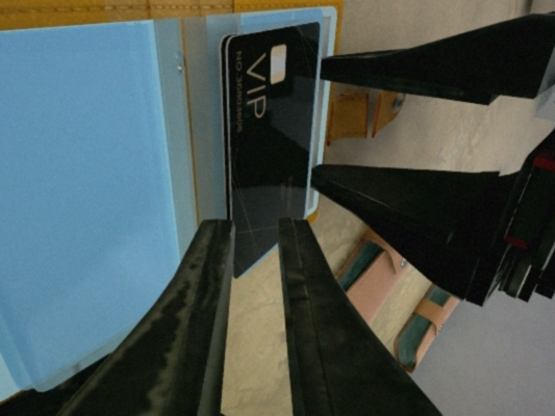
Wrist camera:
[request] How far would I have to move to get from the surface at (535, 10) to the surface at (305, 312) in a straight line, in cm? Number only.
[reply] 39.7
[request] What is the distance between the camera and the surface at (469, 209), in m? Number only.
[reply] 0.164
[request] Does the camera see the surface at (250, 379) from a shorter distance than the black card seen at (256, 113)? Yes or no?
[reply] no
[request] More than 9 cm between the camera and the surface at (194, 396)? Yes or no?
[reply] no
